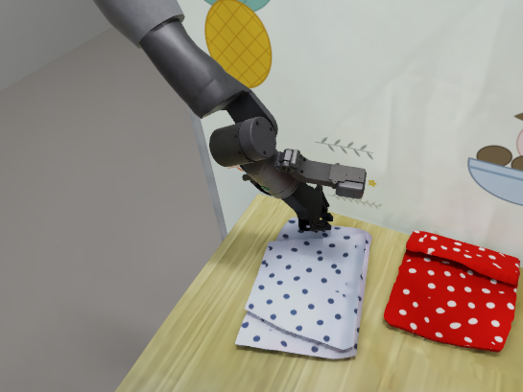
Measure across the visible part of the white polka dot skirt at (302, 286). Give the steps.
Actual size ~ 18.2 cm
Opposite edges: (255, 279), (363, 296)
Size in pixels = sqrt((363 - 255)**2 + (296 - 279)**2) = 109 px
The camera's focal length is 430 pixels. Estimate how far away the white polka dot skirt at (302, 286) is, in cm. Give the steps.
Distance from the camera = focal length * actual size / size in pixels = 430 * 18.2 / 109 = 71.8 cm
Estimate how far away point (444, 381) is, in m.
0.612
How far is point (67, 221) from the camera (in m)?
1.872
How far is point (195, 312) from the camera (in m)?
0.697
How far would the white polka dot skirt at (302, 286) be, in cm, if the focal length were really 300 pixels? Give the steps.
Distance from the camera = focal length * actual size / size in pixels = 300 * 18.2 / 109 = 50.1 cm
